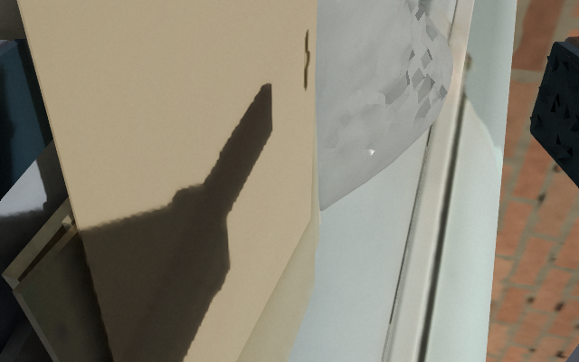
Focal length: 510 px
Operator: Does the camera see the spot at pixel x=301, y=47 from a shorter distance than the spot at pixel x=528, y=278? Write 1 for yes and 0 for no.
Robot: 1
Operator: What's the spatial distance between the spot at pixel x=175, y=311 and the spot at pixel x=528, y=278? A rough figure will do.
Robot: 60 inches
Operator: How far does the spot at pixel x=94, y=274 lie from the point of view of this shot? A rough figure will do.
Robot: 4 inches
